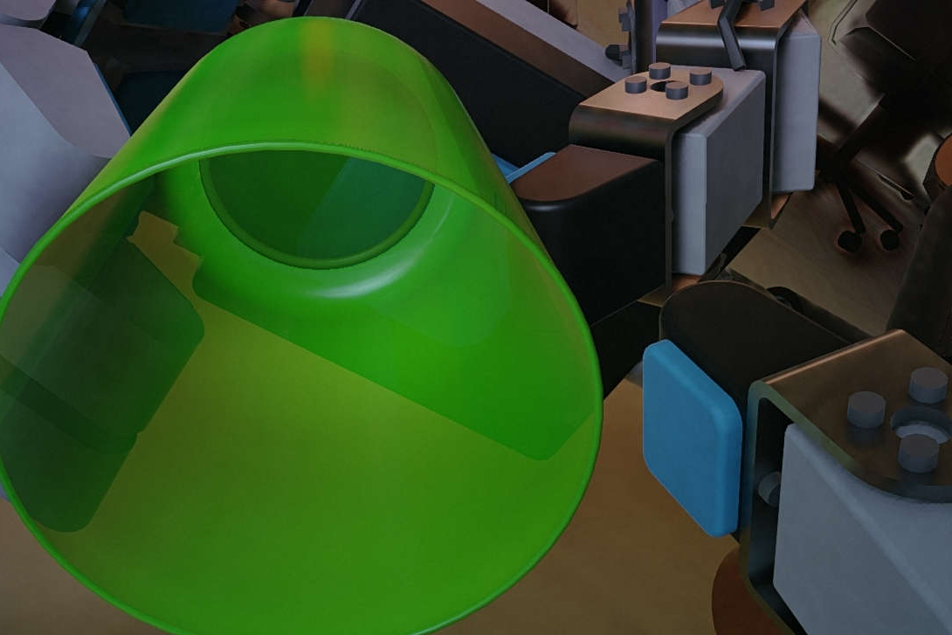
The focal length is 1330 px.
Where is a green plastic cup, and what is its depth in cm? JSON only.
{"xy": [409, 357], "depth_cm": 23.2}
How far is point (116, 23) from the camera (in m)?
0.282
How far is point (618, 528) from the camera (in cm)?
63.3
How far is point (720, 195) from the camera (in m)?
0.234
